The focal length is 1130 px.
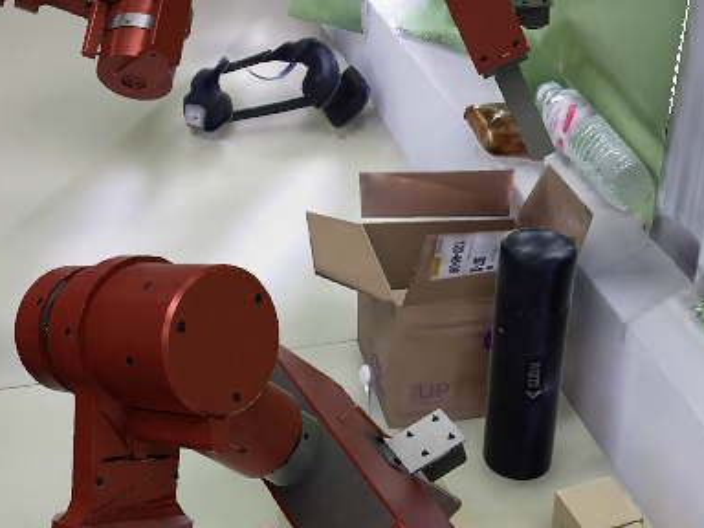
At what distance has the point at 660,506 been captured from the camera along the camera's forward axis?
2.945ft

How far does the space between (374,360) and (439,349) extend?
3.69 inches

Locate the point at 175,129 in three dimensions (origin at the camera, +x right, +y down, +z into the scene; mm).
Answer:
(-245, -187, 1573)

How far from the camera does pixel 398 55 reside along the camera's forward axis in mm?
1478

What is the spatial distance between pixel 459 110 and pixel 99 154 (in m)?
0.51

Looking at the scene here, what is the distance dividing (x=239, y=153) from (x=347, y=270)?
57.3 cm

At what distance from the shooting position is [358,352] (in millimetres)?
1125

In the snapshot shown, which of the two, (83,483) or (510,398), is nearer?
(83,483)

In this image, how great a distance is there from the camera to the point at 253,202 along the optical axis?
1.39 meters

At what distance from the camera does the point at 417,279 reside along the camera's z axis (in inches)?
37.27

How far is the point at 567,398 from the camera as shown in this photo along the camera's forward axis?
105.8 cm

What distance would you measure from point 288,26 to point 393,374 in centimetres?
106.9

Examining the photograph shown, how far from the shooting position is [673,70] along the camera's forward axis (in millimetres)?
938

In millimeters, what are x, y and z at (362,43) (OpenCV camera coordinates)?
(15, -327, 1668)

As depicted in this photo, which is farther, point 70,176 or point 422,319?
point 70,176

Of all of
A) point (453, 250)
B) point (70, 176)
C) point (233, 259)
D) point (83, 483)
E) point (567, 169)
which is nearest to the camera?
point (83, 483)

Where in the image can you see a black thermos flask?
[521, 417]

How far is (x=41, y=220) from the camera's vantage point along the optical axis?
1.35m
